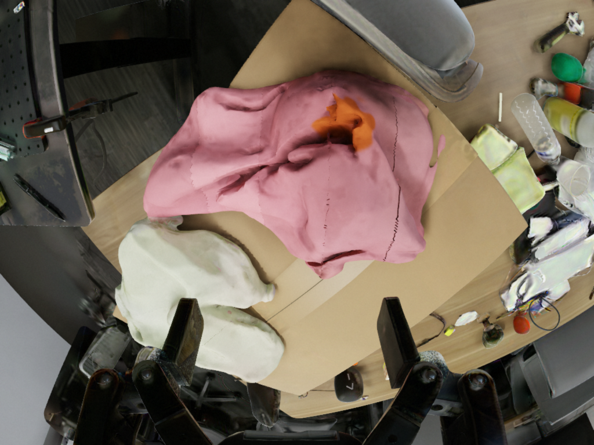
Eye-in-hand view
<question>What is the true 3D distance from the crumpled cloth seen at [169, 275] to the translucent cup seen at [566, 175]?</question>
<answer>around 29 inches</answer>
<question>Tell me how far it is between the clear plastic bottle seen at [530, 109] and the adjustable wrench seen at [565, 28].</question>
<answer>around 9 inches</answer>
<question>Distance of the clear plastic bottle seen at [530, 109] from the lens?</question>
<answer>around 15 inches</answer>
<question>Distance of the pink cloth seen at [370, 164] relative to the surface at [529, 194]?</question>
<answer>around 18 inches</answer>
<question>Please give distance of the surface at [368, 442] from the surface at [163, 278].</question>
<answer>around 10 inches</answer>
<question>What's the distance to the crumpled cloth seen at [169, 275] from the camera position?</question>
<answer>around 11 inches</answer>
